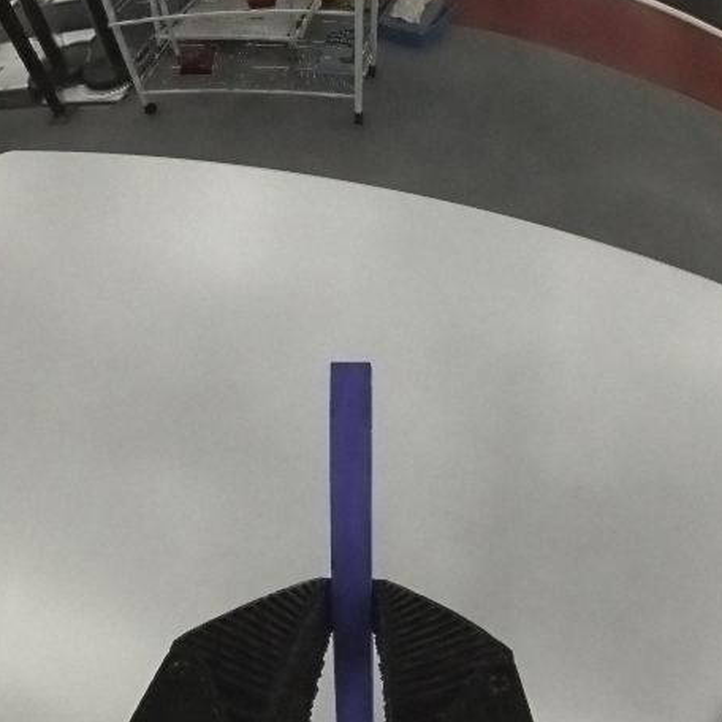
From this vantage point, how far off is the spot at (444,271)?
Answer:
24.7 cm
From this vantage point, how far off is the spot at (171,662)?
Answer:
8.1 cm
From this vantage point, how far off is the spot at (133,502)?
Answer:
20.8 cm
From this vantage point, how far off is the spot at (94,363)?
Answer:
23.1 cm
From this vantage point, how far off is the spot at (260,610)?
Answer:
10.5 cm
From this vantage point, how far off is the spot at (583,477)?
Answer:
21.1 cm
